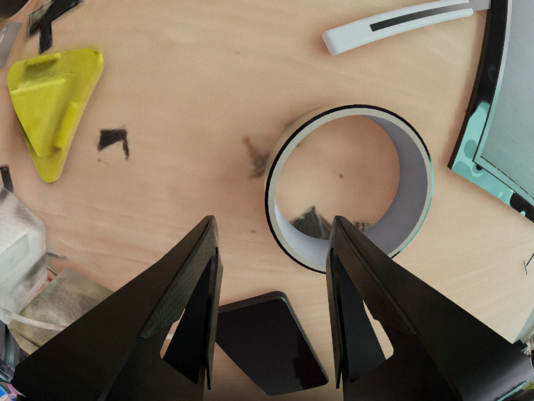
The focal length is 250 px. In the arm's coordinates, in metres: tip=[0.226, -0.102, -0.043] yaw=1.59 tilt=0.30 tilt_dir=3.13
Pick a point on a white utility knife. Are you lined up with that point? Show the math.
White utility knife: at (362, 30)
Going straight down, the gripper lands at: (271, 212)
Offset right in the image ≈ 0.046 m
Offset up in the image ≈ 0.087 m
Image right, in the arm's axes = (cos(yaw), sin(yaw)) = (cos(1.59), sin(1.59)) = (-0.019, 1.000)
Image up, in the arm's axes = (-sin(yaw), cos(yaw)) = (-1.000, -0.019)
Move = offset right × image right + offset up × image up = 0.046 × (-0.019, 1.000) + 0.087 × (-1.000, -0.019) = (-0.088, 0.044) m
Goal = tip + move = (0.226, -0.102) + (-0.088, 0.044) = (0.138, -0.058) m
Distance to move = √((-0.088)² + 0.044²) = 0.098 m
Lined up (within 0.02 m)? 0.098 ≥ 0.02, so no
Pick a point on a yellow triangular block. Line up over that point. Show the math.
Yellow triangular block: at (42, 97)
Going straight down, the gripper lands at: (271, 212)
Offset right in the image ≈ -0.129 m
Offset up in the image ≈ 0.063 m
Image right, in the arm's axes = (cos(yaw), sin(yaw)) = (cos(1.59), sin(1.59)) = (-0.019, 1.000)
Image up, in the arm's axes = (-sin(yaw), cos(yaw)) = (-1.000, -0.019)
Move = offset right × image right + offset up × image up = -0.129 × (-0.019, 1.000) + 0.063 × (-1.000, -0.019) = (-0.061, -0.130) m
Goal = tip + move = (0.226, -0.102) + (-0.061, -0.130) = (0.165, -0.232) m
Distance to move = √((-0.061)² + (-0.130)²) = 0.144 m
Lined up before moving (within 0.02 m)? 0.144 ≥ 0.02, so no
